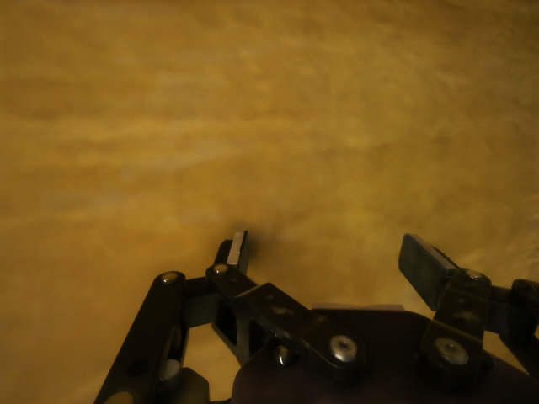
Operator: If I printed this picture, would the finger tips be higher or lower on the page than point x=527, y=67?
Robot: Lower
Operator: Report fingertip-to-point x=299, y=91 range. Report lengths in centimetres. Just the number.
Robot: 9.0
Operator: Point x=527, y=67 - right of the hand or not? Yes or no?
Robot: Yes
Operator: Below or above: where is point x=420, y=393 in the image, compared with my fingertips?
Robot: Below
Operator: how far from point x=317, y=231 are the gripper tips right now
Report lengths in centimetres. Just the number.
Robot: 1.2
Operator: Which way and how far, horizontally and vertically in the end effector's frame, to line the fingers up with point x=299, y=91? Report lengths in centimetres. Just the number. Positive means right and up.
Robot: -1.3, 8.5
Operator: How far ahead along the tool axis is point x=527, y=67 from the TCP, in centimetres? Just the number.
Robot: 14.5
